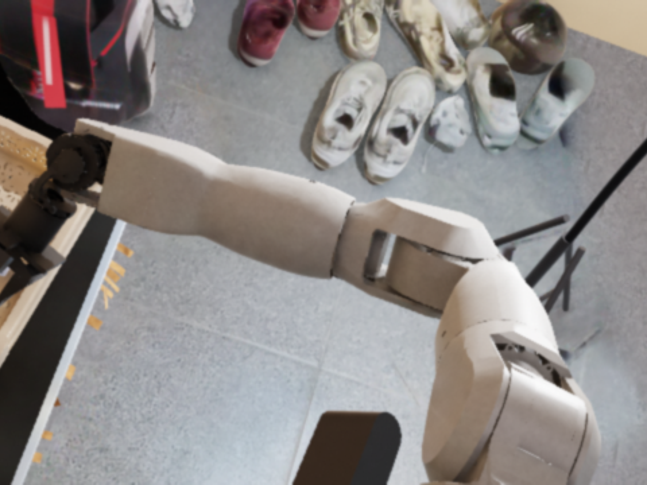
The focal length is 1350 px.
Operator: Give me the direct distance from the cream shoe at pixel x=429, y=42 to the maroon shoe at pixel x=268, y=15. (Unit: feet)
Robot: 1.2 feet.
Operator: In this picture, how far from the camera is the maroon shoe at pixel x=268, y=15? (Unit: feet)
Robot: 9.6 feet.
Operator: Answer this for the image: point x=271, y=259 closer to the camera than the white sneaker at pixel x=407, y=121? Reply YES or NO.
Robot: YES.
